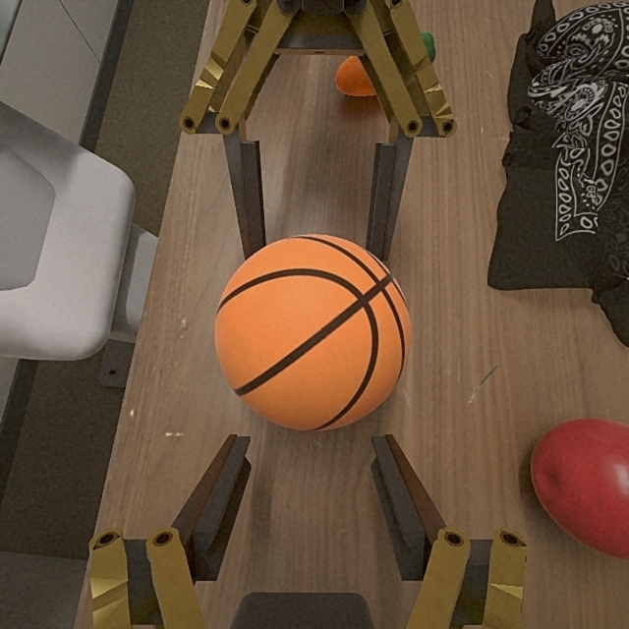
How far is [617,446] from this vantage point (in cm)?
18.5

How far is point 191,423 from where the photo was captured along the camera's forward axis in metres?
0.247

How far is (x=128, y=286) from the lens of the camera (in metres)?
0.552

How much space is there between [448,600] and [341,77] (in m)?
0.343

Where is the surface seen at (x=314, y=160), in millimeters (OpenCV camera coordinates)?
(0, -139, 297)

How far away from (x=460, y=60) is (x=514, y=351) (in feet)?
0.940

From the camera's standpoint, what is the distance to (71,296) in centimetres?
45.0

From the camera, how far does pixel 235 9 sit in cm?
14.6

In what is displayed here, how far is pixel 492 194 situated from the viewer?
0.958 ft

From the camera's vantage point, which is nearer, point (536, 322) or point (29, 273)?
point (536, 322)

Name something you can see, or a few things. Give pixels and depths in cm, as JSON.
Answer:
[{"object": "orange basketball", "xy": [283, 311], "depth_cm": 14.8}]

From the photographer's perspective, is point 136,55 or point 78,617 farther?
point 136,55

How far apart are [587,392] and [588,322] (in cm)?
5.6

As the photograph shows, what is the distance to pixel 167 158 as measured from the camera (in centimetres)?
128.4

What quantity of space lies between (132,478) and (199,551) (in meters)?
0.154

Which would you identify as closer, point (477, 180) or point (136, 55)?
point (477, 180)

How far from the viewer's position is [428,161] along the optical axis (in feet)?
0.979

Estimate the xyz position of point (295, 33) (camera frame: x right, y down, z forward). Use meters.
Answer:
(-0.009, -0.131, 0.154)
